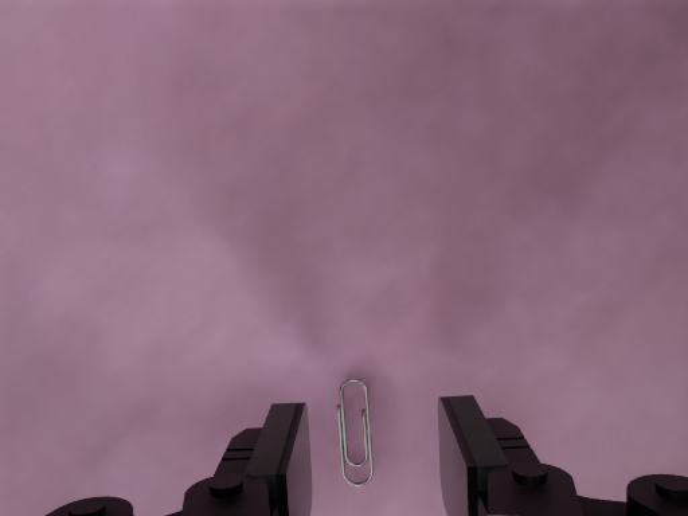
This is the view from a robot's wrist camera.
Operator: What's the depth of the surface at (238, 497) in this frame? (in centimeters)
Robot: 11.0 centimeters
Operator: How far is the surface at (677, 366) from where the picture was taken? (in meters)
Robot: 0.185 meters
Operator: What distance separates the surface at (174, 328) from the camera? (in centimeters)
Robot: 18.5 centimeters
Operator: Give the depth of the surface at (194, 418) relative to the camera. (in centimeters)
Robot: 18.9 centimeters
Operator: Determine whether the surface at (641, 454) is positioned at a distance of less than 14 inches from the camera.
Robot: yes
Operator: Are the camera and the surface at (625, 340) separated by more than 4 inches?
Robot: yes
